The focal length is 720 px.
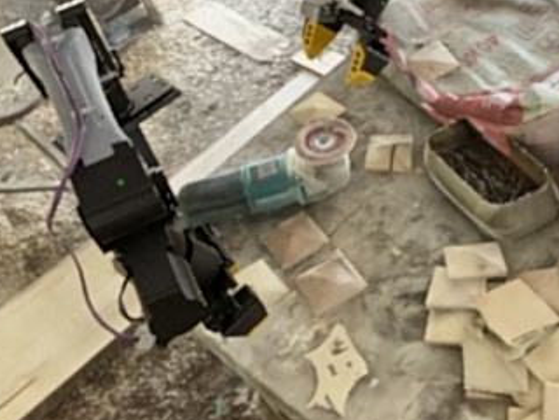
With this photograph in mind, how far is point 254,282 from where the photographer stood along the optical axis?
2.906ft

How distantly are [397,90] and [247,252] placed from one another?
1.214 ft

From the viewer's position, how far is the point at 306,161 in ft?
3.099

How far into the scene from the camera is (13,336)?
194.2cm

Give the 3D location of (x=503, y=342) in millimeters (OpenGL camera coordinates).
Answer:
(250, -146, -778)

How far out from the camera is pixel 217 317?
79.6 cm

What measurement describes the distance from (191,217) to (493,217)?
1.353 feet

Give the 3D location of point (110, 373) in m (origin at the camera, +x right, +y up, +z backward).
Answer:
(-0.416, -0.407, -1.854)

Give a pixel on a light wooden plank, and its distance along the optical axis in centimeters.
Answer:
(6, 349), 192.1 centimeters

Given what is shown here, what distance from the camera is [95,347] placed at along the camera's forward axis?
6.076 feet

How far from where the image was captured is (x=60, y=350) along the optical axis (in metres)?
1.873

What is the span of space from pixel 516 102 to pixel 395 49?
294mm

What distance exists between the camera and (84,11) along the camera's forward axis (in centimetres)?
77.2

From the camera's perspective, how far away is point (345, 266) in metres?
0.923
